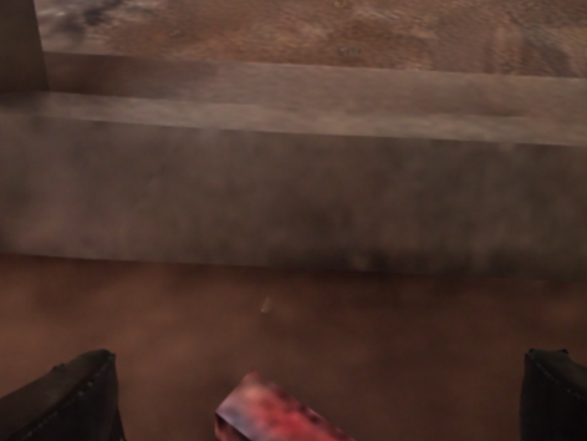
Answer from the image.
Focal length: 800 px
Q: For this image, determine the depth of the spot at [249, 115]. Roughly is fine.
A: around 14 cm
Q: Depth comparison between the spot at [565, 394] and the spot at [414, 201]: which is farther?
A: the spot at [414, 201]
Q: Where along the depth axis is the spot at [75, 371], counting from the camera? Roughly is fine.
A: around 9 cm
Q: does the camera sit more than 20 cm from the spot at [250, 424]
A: nope
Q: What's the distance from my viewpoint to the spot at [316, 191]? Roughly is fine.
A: around 15 cm
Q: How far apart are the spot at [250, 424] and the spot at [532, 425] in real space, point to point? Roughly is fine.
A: around 4 cm
